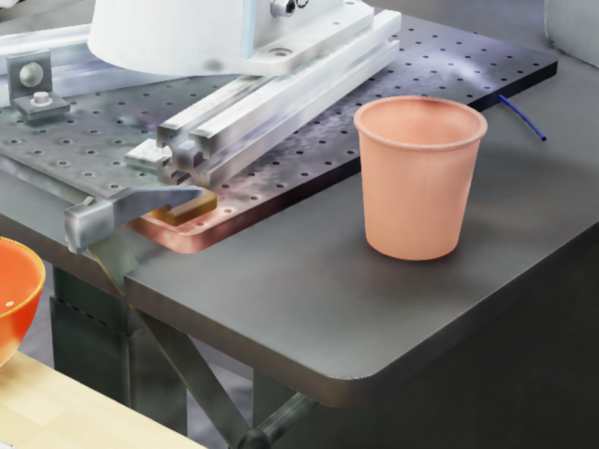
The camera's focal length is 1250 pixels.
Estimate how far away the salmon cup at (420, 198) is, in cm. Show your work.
True size ≈ 10.3 cm
Edges: (420, 96), (420, 259)
Size in the image = 259 - 96 = 163 px
Distance from the camera = focal length * true size / size in the image = 1250 * 10.3 / 163 = 79.0 cm
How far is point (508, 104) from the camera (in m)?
0.970
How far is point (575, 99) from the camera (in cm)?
100.2
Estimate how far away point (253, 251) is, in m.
0.757
